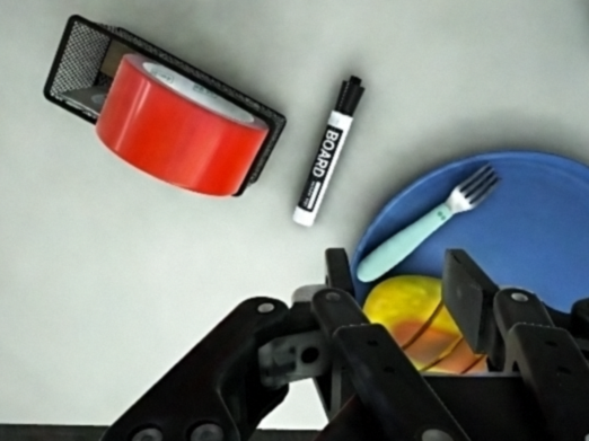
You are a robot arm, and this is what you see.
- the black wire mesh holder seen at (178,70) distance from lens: 28.4 cm.
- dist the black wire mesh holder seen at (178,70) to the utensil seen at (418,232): 21.2 cm.
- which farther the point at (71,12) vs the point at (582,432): The point at (71,12).
